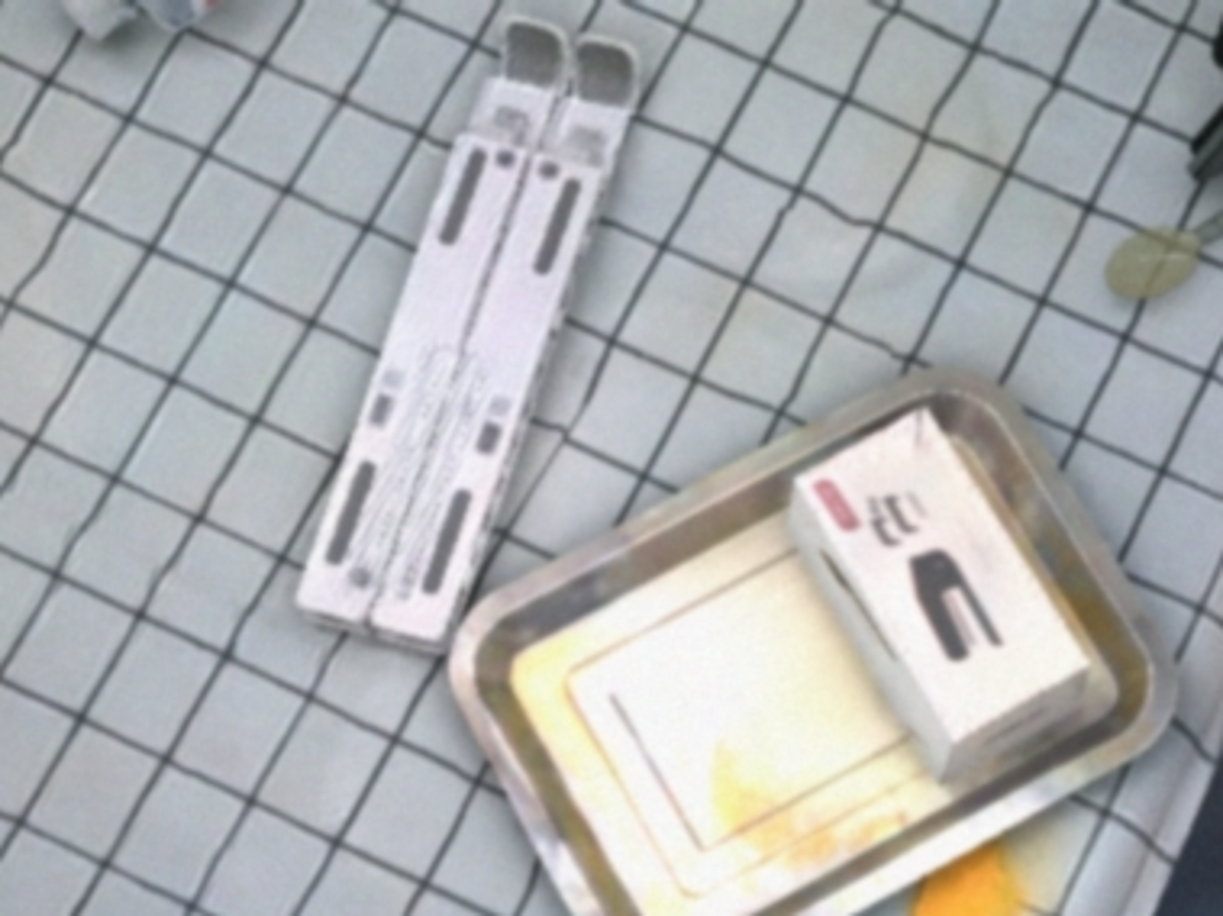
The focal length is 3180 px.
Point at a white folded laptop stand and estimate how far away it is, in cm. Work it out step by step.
Position in the image: (414, 591)
Endpoints: (397, 306), (548, 358)
Span in the image = sqrt((548 - 397)^2 + (358 - 306)^2) = 160 px
Actual span ≈ 6.5 cm
Distance from the camera = focal length * actual span / span in the image = 3180 * 6.5 / 160 = 129.2 cm
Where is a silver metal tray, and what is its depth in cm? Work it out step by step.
Position in the image: (676, 782)
Endpoints: (526, 834), (1093, 522)
Span in the image = sqrt((1093 - 526)^2 + (834 - 522)^2) = 647 px
Actual span ≈ 26.0 cm
Distance from the camera = focal length * actual span / span in the image = 3180 * 26.0 / 647 = 127.8 cm
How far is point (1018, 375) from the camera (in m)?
1.329
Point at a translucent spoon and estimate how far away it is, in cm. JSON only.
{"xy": [1127, 266], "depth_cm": 134.0}
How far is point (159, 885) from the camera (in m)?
1.248
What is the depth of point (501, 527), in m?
1.300
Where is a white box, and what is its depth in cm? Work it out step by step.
Position in the image: (930, 601)
Endpoints: (849, 448), (1023, 738)
Span in the image = sqrt((1023 - 849)^2 + (738 - 448)^2) = 338 px
Actual span ≈ 13.3 cm
Distance from the camera = focal length * actual span / span in the image = 3180 * 13.3 / 338 = 125.1 cm
